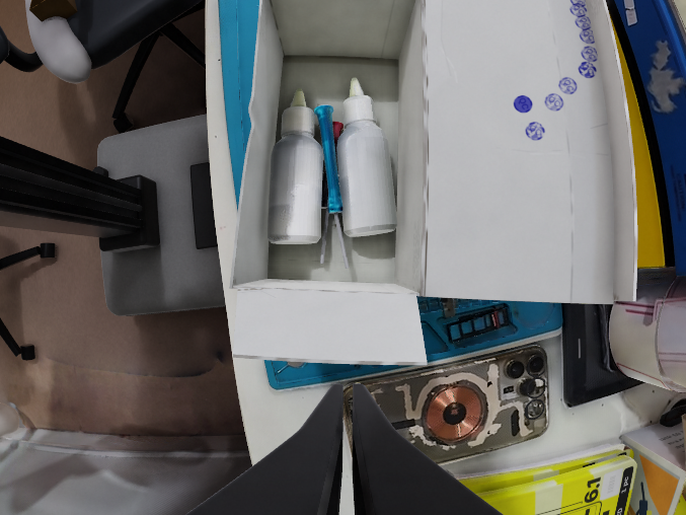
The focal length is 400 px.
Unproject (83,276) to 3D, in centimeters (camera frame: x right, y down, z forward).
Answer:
(-80.6, 5.8, 107.3)

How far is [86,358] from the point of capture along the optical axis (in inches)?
42.08

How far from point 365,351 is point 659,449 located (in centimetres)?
30.0

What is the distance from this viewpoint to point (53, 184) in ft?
1.610

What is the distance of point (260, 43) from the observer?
0.196 m

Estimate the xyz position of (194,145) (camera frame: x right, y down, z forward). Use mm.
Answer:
(-355, -266, 889)

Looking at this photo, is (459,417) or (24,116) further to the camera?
(24,116)

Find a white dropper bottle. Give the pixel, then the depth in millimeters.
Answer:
(354,153), 248 millimeters

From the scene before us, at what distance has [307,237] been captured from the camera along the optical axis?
24.7 centimetres

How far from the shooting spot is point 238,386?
0.283 m

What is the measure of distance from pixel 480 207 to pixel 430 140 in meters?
0.041

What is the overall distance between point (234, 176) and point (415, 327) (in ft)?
0.605

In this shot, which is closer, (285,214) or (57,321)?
(285,214)

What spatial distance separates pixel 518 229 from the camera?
16.8 centimetres

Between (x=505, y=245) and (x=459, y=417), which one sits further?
(x=459, y=417)

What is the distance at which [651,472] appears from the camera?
0.231 metres

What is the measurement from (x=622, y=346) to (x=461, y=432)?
5.55 inches

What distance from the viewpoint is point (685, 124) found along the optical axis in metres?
0.157
